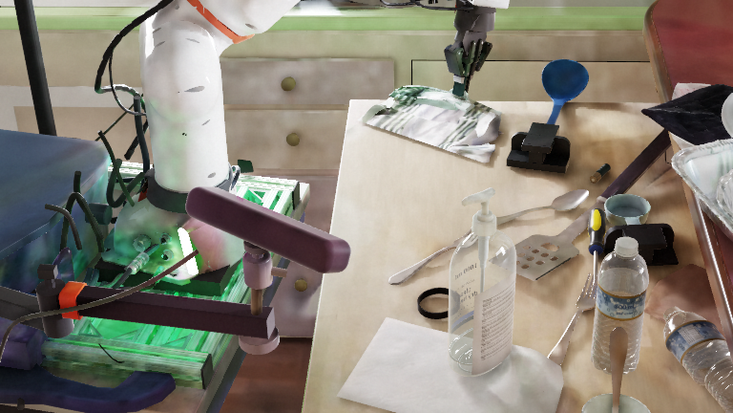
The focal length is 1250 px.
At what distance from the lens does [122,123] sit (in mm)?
2882

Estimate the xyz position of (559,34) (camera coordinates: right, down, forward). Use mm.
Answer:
(414, -367, 2678)

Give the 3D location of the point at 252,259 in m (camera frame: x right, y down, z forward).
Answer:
(-0.102, 0.048, 1.122)

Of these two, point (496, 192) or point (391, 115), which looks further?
point (391, 115)

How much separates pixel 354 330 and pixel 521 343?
233 millimetres

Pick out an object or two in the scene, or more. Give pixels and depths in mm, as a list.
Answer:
- clear pump bottle (491, 283): 1578 mm
- metal spoon (562, 204): 2007 mm
- white striped towel (448, 111): 2260 mm

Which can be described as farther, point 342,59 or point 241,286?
point 342,59

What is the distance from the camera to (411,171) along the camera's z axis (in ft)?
6.91

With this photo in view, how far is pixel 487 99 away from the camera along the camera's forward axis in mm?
2786

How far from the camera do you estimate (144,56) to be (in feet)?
5.58

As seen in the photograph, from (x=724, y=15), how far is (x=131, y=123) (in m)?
1.36

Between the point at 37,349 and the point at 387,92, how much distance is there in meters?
1.21

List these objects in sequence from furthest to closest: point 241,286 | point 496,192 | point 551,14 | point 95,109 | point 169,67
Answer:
point 95,109, point 551,14, point 496,192, point 241,286, point 169,67

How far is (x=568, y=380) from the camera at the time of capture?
165.6 cm

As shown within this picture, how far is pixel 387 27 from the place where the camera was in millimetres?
2662

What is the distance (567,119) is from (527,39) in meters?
0.50

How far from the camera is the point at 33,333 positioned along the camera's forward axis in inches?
69.53

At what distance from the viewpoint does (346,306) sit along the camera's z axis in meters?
1.80
